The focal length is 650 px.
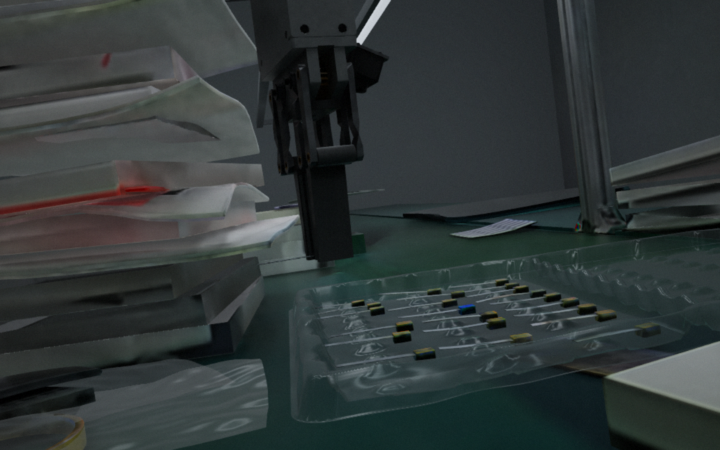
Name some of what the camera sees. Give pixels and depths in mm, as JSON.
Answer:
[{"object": "grey metal rail", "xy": [575, 27], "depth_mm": 975}, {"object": "black sheet", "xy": [500, 206], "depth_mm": 1740}]

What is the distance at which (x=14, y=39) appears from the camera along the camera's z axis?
1.544 feet

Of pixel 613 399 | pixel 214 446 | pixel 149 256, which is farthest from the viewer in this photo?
pixel 149 256

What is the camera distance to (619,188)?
171.0cm

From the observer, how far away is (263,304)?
721 millimetres

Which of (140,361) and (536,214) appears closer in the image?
(140,361)

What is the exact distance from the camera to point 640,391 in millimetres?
204

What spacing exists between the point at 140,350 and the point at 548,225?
882 millimetres

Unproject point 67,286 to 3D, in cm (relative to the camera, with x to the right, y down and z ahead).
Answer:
(-21.2, 4.5, 46.7)

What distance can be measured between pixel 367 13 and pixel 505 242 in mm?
1268

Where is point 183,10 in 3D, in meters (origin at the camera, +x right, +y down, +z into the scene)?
(-0.137, -0.167, 0.502)

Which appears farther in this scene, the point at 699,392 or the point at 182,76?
the point at 182,76

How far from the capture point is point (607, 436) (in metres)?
0.26

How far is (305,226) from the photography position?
1.394 ft

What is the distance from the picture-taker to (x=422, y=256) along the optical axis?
1.00 meters

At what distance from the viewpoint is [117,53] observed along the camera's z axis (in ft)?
1.52

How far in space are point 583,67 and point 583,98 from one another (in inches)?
1.88

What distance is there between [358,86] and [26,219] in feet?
0.79
